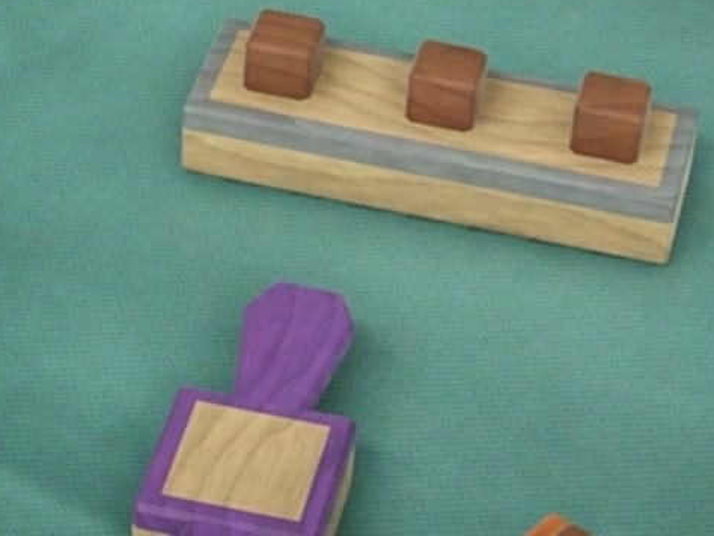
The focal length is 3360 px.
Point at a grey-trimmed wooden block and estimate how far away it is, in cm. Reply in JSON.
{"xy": [351, 148], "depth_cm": 63.5}
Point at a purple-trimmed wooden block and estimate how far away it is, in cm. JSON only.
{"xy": [271, 443], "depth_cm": 56.7}
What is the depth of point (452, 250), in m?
0.636
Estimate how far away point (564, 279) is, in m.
0.632
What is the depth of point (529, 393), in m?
0.606
